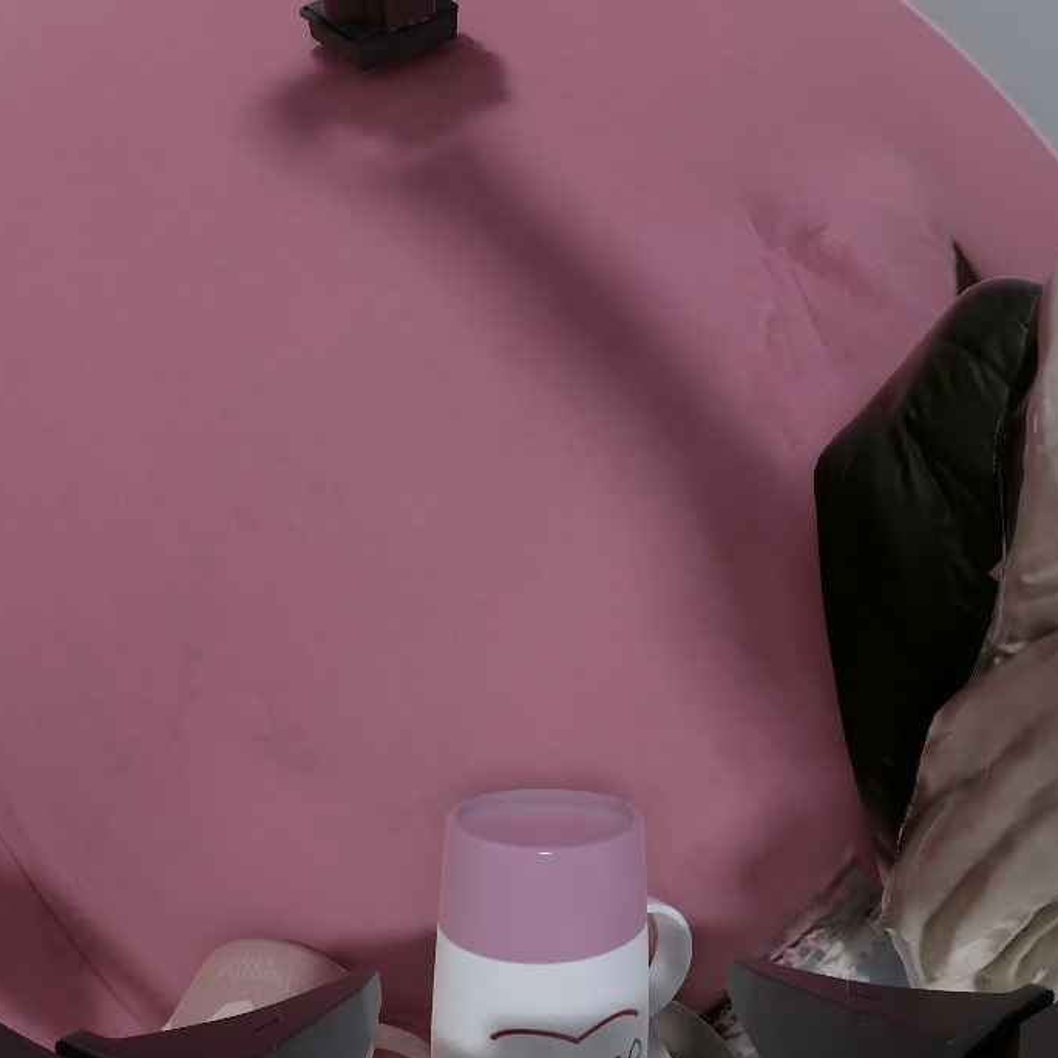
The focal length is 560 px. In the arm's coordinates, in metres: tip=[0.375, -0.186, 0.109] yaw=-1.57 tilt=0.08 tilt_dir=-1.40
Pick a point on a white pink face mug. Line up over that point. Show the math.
White pink face mug: at (524, 993)
Spot straight below the gripper: (546, 943)
Offset right in the picture ~ -0.006 m
Offset up in the picture ~ -0.018 m
Picture right, in the arm's axes = (cos(yaw), sin(yaw)) = (cos(-1.57), sin(-1.57)) = (0.001, -1.000)
Picture up, in the arm's axes = (-sin(yaw), cos(yaw)) = (1.000, 0.001)
Move = offset right * picture right + offset up * picture up = -0.006 * (0.001, -1.000) + (-0.018) * (1.000, 0.001) = (-0.018, 0.006) m
Target = tip + move = (0.375, -0.186) + (-0.018, 0.006) = (0.357, -0.180) m
Length of the move = sqrt((-0.018)**2 + 0.006**2) = 0.019 m
Already lined up (within 0.02 m)? 0.019 < 0.02, so yes
